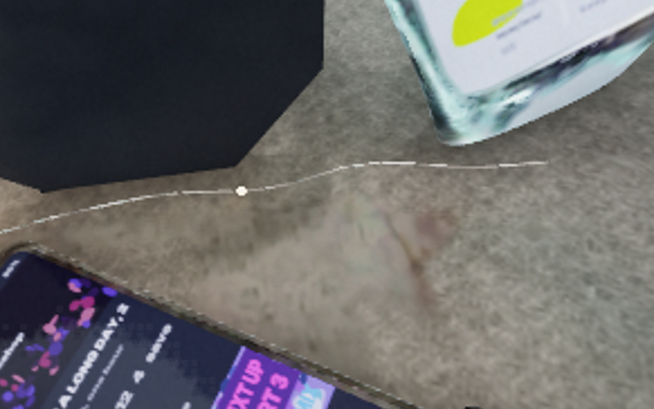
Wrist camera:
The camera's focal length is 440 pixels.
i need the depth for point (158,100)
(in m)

about 0.136m

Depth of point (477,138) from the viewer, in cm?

about 16.7cm

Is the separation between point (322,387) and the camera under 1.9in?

no

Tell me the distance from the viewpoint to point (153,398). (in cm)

about 10.7cm

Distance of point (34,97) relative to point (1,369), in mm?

about 81mm

